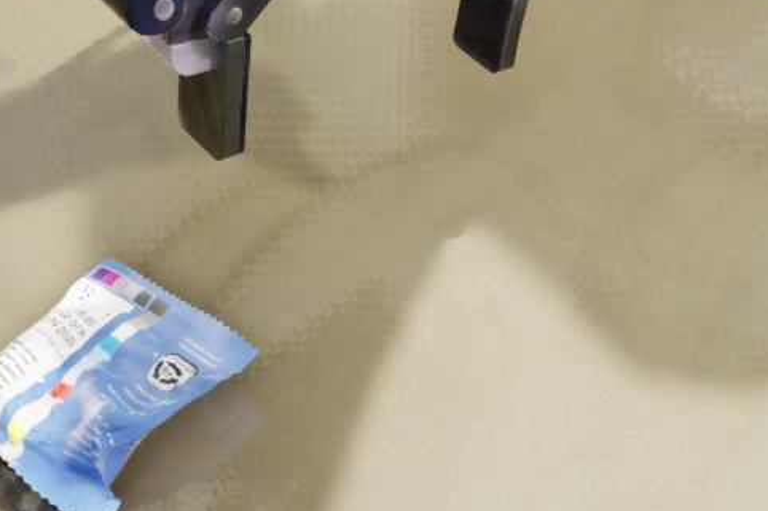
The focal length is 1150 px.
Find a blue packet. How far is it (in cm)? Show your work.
Position in the image: (82, 424)
Endpoints: (20, 475), (178, 297)
Size in the image = √((178 − 20)² + (475 − 297)²) = 238 px
Real size ≈ 6.9 cm
Depth = focal length × real size / size in the image = 1150 × 6.9 / 238 = 33.3 cm
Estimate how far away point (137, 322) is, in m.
0.34
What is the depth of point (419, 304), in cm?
37.0
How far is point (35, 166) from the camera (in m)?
0.40
